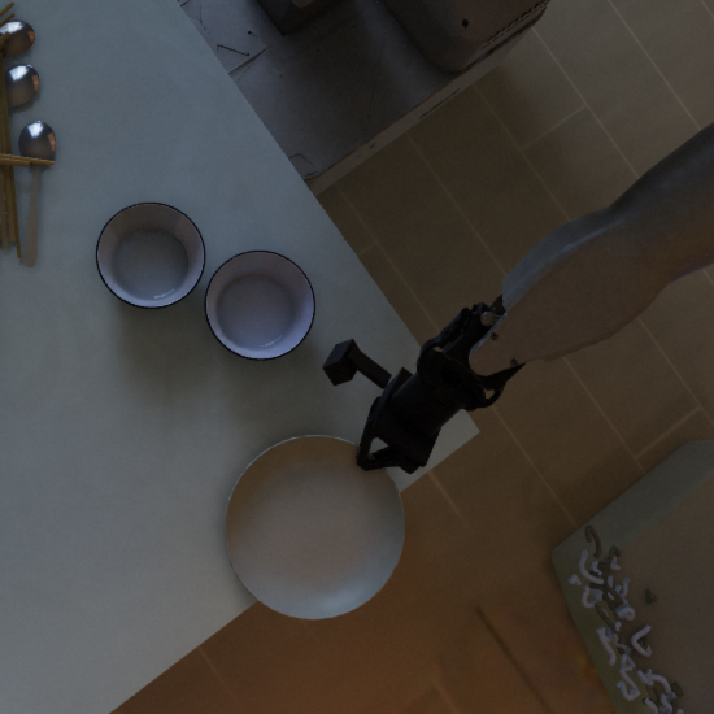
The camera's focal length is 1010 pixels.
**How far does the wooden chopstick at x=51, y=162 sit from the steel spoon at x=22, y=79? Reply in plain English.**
It comes to 10 centimetres.

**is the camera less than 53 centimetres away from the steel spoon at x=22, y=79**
no

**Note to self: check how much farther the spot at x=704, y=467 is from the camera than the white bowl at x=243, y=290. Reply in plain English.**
46 centimetres behind.

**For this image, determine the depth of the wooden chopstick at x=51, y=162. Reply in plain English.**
106 centimetres.

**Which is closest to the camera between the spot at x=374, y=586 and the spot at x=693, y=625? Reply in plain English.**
The spot at x=374, y=586 is closer to the camera.

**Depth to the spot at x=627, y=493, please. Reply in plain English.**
About 167 centimetres.

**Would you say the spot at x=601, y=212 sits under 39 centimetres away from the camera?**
no

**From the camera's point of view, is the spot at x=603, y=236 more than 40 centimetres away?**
yes

